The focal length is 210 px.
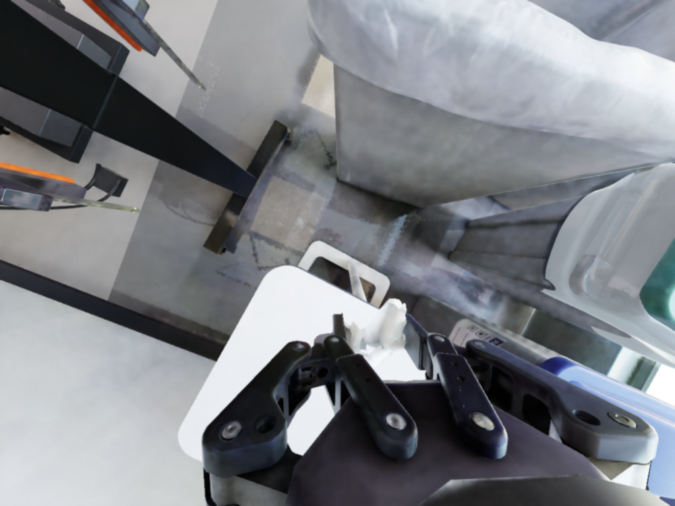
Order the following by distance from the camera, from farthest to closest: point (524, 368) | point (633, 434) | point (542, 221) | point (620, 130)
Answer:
point (542, 221) > point (620, 130) > point (524, 368) > point (633, 434)

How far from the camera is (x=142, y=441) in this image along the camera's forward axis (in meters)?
0.529

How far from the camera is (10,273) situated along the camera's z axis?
2.811ft

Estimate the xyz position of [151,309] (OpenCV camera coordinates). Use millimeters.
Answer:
(-822, 250, 938)

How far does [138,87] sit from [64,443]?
1.185 meters

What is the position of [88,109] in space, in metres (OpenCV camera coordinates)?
(-0.334, -0.193, 0.285)

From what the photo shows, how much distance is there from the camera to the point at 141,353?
0.762 meters

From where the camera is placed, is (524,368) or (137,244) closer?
(524,368)

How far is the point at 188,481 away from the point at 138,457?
13.2 centimetres

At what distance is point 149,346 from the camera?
803mm

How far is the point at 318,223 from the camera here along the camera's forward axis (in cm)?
93.2

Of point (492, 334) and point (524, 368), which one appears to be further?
point (492, 334)

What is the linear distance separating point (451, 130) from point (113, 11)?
437 mm

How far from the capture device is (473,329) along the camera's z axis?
0.577m

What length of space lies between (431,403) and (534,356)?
1.697 ft

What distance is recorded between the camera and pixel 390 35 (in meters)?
0.194

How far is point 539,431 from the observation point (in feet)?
0.216

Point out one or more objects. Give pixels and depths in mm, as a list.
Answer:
- recycling bin (547, 253): 537 mm
